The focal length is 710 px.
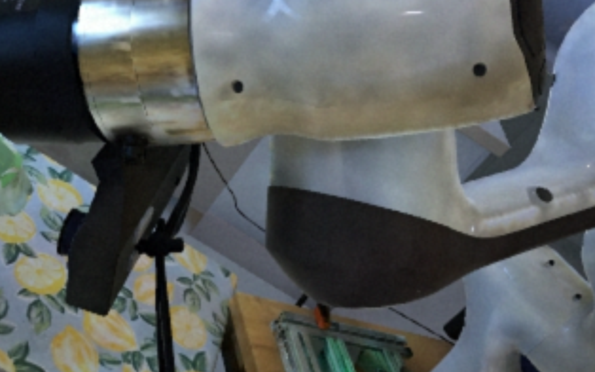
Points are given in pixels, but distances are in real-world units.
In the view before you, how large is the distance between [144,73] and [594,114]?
0.296 meters

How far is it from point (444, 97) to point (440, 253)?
0.107 metres

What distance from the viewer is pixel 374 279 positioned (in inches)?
13.48

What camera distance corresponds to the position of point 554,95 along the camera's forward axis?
48.3 cm

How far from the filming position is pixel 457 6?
24.8 centimetres

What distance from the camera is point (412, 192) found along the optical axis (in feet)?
1.122

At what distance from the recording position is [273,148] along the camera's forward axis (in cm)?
36.7

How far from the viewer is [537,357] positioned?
855 millimetres

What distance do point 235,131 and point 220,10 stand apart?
0.167 feet

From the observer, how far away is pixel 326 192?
1.122ft

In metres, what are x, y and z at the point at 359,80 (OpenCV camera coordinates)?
(0.022, -0.038, 0.259)

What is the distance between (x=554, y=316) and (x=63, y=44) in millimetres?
699

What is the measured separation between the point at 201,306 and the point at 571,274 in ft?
1.852

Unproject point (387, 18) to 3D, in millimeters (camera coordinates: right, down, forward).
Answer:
(31, -59, 250)

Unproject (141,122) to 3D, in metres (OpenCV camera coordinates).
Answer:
(-0.064, -0.026, 0.282)

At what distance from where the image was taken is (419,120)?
27.5 centimetres

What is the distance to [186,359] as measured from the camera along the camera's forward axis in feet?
3.509
